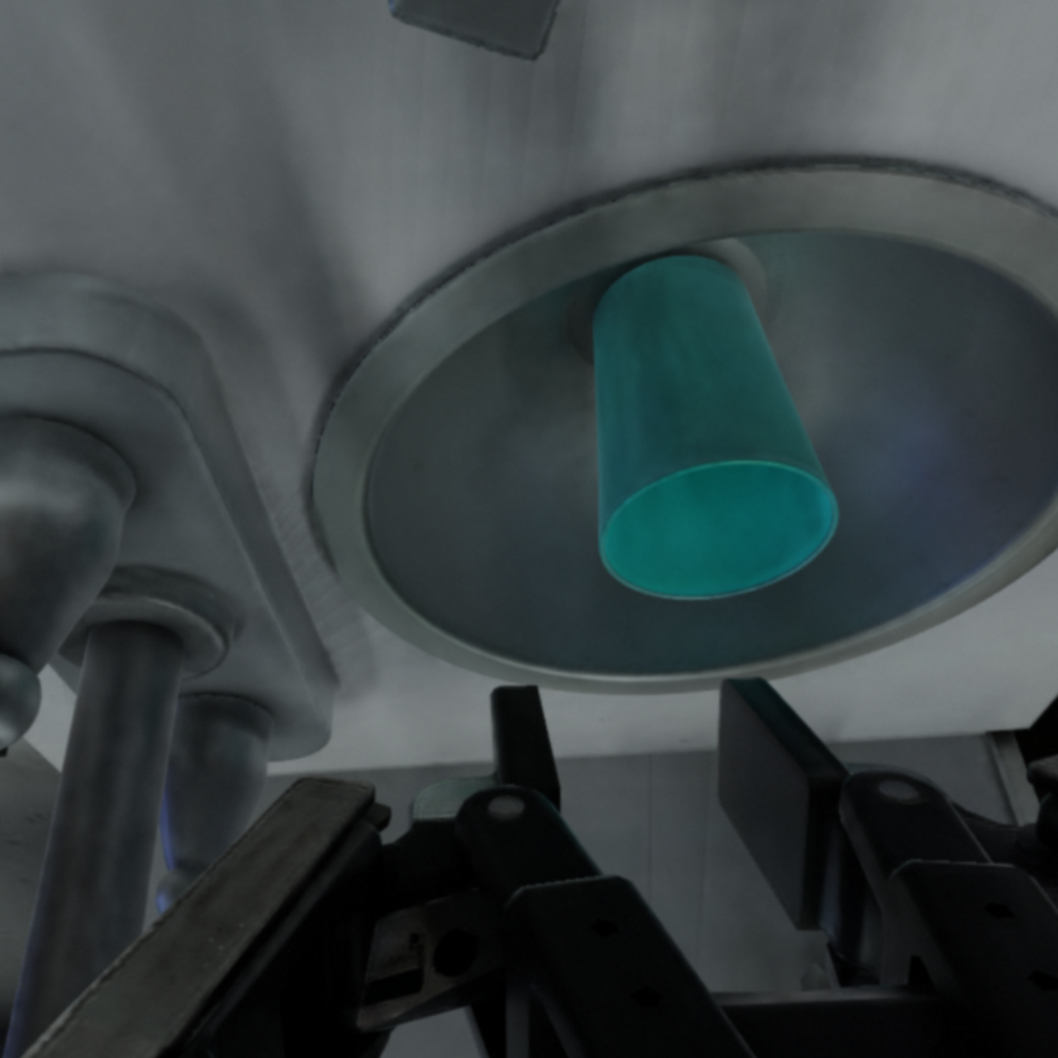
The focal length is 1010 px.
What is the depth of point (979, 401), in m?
0.224
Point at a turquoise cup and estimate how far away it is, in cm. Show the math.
Location: (755, 475)
Opposite edges: (613, 283), (745, 592)
Size in pixels = √((745 − 613)² + (592 − 283)²) = 336 px
True size ≈ 7.7 cm
Depth = focal length × true size / size in pixels = 1010 × 7.7 / 336 = 23.1 cm
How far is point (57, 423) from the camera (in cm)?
16.5
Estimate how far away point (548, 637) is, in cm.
26.9
